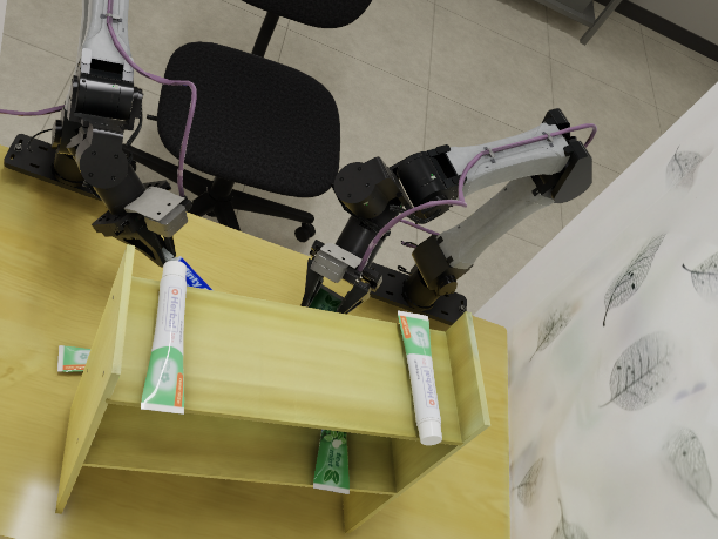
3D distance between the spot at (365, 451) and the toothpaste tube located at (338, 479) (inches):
2.7
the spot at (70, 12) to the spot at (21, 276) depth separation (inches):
56.1
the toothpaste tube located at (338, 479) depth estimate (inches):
40.8
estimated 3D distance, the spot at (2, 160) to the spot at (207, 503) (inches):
25.5
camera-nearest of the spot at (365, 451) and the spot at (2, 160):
spot at (365, 451)
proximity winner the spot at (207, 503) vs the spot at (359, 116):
spot at (207, 503)
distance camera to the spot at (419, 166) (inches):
42.9
